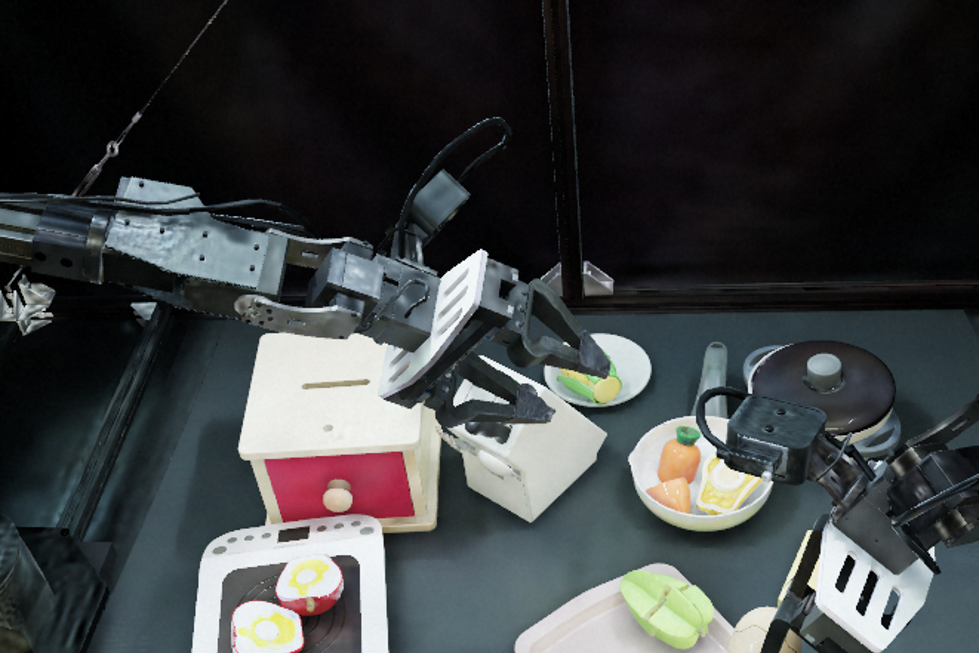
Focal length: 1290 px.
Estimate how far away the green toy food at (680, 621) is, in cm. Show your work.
Physical size ≈ 4.7 cm
Opposite edges: (665, 642), (703, 592)
Size in pixels = √((703 - 665)² + (642 - 592)²) = 63 px
Distance = focal length × physical size / size in pixels = 1290 × 4.7 / 63 = 96.2 cm
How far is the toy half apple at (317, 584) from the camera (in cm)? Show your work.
Physical size ≈ 5.4 cm
Opposite edges: (276, 584), (343, 584)
Size in pixels = 343 - 276 = 67 px
Distance = focal length × physical size / size in pixels = 1290 × 5.4 / 67 = 104.0 cm
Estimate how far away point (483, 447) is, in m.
1.038
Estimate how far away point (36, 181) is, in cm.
130.4
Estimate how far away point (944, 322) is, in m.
1.214
